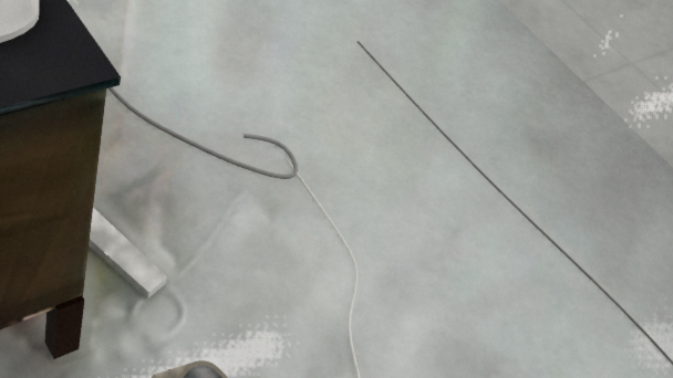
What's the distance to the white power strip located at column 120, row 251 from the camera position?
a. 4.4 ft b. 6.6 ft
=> b
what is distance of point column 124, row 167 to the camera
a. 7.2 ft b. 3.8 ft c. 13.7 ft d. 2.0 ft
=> a
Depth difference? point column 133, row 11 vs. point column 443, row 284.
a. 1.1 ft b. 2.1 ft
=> a
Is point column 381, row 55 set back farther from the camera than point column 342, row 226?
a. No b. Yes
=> b
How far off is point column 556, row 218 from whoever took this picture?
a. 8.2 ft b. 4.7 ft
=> a
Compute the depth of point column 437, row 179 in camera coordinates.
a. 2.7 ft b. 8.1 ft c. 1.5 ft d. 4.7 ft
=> b
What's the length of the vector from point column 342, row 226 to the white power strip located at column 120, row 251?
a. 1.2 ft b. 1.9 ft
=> b
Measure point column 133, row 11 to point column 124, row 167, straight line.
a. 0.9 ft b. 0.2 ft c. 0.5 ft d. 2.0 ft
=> d
